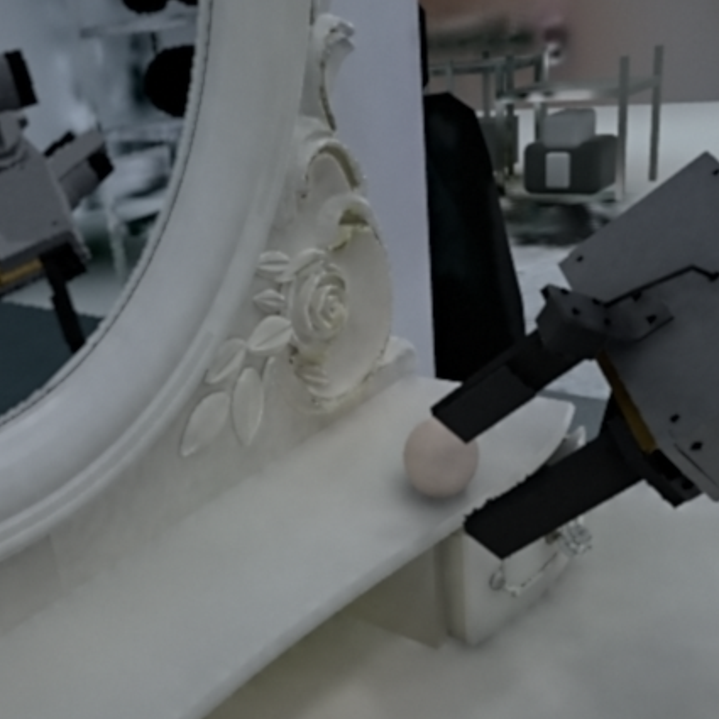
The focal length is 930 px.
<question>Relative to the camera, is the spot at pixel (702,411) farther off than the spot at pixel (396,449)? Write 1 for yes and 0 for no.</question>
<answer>0</answer>
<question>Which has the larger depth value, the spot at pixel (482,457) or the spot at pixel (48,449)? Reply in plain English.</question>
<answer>Comparing how far the spot at pixel (482,457) and the spot at pixel (48,449) are from the camera, the farther is the spot at pixel (482,457).</answer>
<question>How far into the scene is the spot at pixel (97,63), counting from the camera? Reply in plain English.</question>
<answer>The estimated depth of the spot at pixel (97,63) from the camera is 46.8 cm.</answer>
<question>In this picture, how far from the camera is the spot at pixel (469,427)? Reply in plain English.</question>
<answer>The spot at pixel (469,427) sits 50.1 cm from the camera.</answer>
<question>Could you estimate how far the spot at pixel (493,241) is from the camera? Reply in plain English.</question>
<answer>The spot at pixel (493,241) has a depth from the camera of 145.4 cm.</answer>
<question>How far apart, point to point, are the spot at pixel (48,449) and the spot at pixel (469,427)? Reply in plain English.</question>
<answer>distance from the spot at pixel (48,449) to the spot at pixel (469,427) is roughly 21.8 cm</answer>
